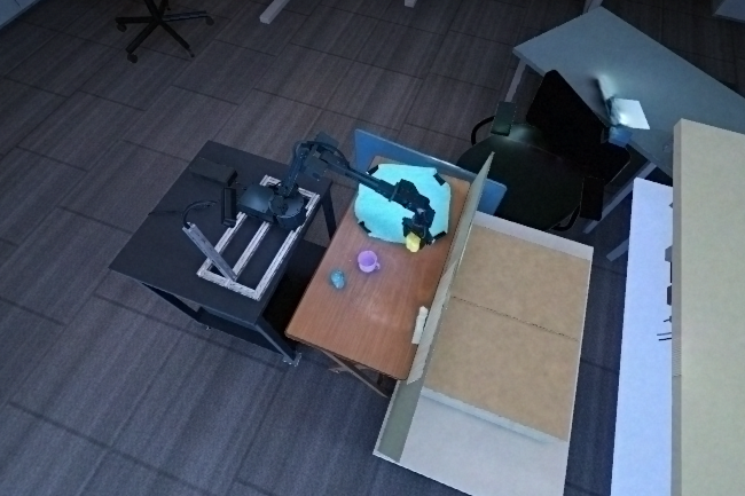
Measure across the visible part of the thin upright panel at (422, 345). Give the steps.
Actual size ≈ 80.6 cm
Endpoints: (388, 456), (472, 183)
Size in pixels = √((472 - 388)² + (456 - 183)²) = 286 px
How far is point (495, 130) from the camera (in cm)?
144.1
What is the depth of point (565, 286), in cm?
103.8
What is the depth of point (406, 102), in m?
2.371
